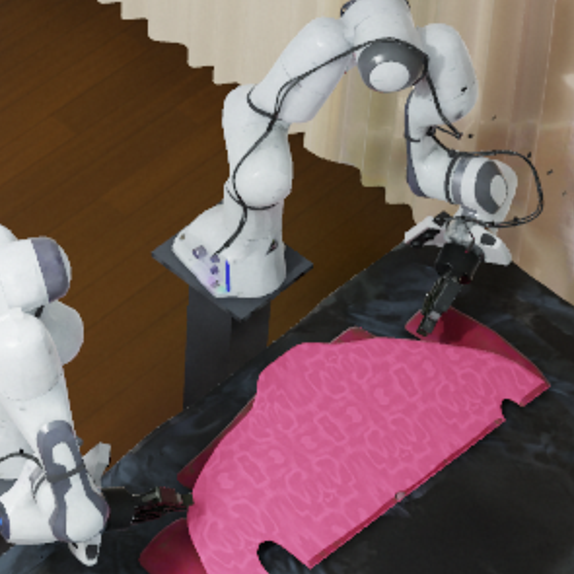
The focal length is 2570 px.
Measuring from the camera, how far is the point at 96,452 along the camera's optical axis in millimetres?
4292

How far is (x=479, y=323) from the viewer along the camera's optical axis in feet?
15.784

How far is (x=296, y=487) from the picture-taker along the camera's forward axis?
4491mm

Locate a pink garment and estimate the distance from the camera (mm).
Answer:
(318, 403), 4590 mm

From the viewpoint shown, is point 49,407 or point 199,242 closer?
point 49,407

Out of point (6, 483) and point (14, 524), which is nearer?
point (14, 524)

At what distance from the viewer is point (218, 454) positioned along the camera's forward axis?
4490 millimetres

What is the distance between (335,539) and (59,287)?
0.791 metres

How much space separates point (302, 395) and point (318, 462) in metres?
0.133

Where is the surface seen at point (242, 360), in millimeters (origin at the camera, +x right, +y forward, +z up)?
(-88, 5031, -145)

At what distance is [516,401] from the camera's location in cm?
468.8

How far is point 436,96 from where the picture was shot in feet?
14.716

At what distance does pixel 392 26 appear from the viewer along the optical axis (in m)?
4.395

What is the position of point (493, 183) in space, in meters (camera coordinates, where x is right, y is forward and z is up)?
(0.375, 4.679, 0.188)

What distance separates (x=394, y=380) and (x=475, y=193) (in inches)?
14.57

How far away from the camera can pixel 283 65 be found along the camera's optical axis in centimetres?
446.8

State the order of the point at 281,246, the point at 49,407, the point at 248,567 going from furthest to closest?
the point at 281,246, the point at 248,567, the point at 49,407

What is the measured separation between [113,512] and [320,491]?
411 millimetres
